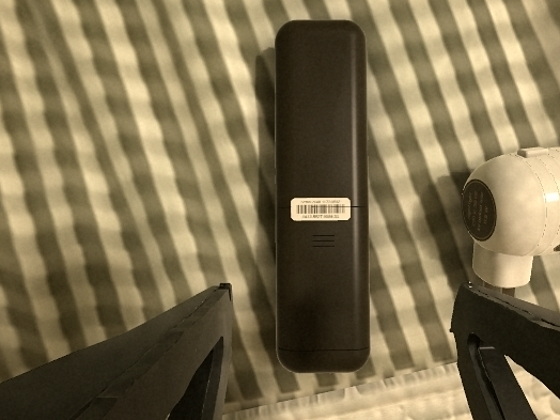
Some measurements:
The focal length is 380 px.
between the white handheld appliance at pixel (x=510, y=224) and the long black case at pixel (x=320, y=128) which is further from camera the long black case
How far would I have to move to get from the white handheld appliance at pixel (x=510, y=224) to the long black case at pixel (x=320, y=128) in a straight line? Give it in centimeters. around 8.4 cm
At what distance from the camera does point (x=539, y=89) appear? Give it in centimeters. around 18.2 cm
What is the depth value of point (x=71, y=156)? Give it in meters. around 0.202 m
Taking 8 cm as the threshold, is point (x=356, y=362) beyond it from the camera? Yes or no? yes
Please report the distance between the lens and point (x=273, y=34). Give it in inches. around 7.6 in
